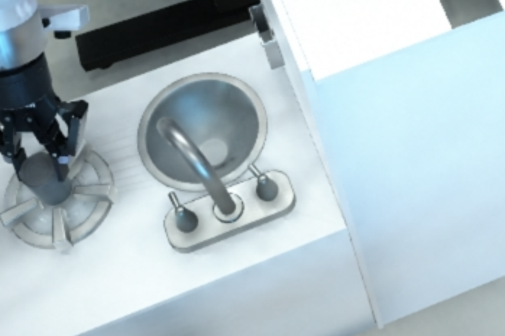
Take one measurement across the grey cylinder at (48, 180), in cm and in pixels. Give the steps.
Real span ≈ 7.0 cm
Edge pixels: (26, 158), (66, 198)
Apparent span = √((66 − 26)² + (198 − 158)²) = 57 px
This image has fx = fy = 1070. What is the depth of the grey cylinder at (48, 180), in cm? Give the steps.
Distance from the camera = focal length × real span ÷ apparent span = 1070 × 7.0 ÷ 57 = 131.4 cm
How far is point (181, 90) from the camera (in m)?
1.368
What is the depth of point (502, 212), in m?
1.423
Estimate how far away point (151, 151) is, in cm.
133.2
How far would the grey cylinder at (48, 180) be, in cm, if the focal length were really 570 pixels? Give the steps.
Distance from the camera = focal length × real span ÷ apparent span = 570 × 7.0 ÷ 57 = 70.0 cm
